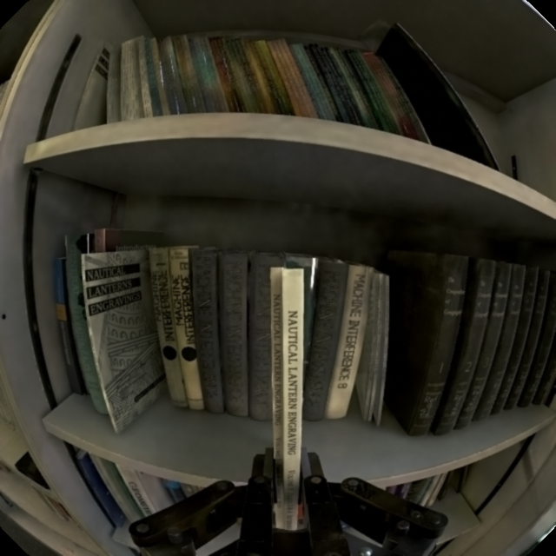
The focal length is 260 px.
Q: Would the gripper still be short of the journal issues at 213,86 after advancing 4.4 centimeters in the direction it points? (Y/N)
A: Y.
Q: Would the gripper still be short of the grey volume at 204,322 after advancing 30 centimeters in the direction it points? (Y/N)
A: N.
Q: Would the gripper still be short of the surface at 475,128 after advancing 10 centimeters in the direction it points? (Y/N)
A: N.
